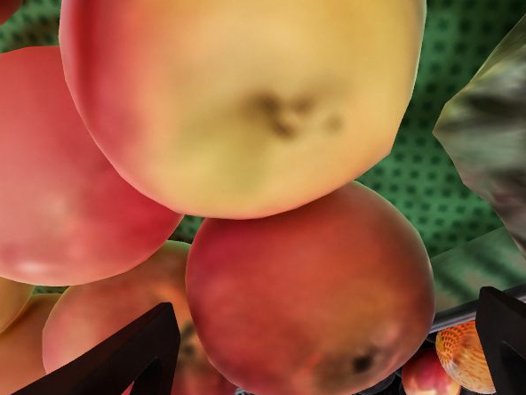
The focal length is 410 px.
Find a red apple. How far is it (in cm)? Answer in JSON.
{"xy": [331, 314], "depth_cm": 9.5}
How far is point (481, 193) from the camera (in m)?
0.09
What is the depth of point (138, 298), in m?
0.14
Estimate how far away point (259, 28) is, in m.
0.06
